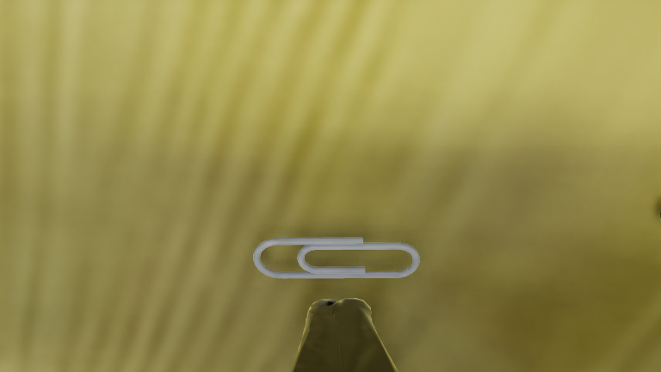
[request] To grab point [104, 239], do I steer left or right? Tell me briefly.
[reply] My answer: left.
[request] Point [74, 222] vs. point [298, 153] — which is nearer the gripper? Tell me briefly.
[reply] My pick is point [298, 153].
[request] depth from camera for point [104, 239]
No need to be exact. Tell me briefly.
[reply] It's roughly 0.12 meters from the lens.
